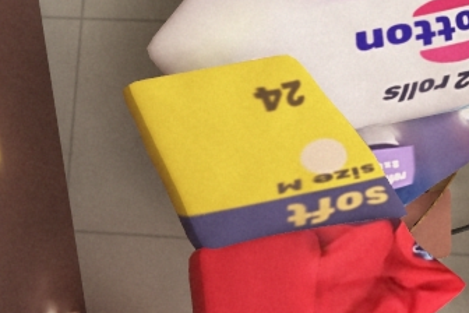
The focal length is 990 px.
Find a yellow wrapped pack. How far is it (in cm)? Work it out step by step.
Location: (251, 144)
Endpoints: (248, 60), (279, 233)
Apparent size = sqrt((279 - 248)^2 + (233 - 60)^2) = 176 px
Physical size: about 15.0 cm
Distance = focal length * physical size / apparent size = 990 * 15.0 / 176 = 84.4 cm
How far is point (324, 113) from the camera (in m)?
0.838
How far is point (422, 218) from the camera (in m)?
0.936
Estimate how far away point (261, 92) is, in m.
0.844
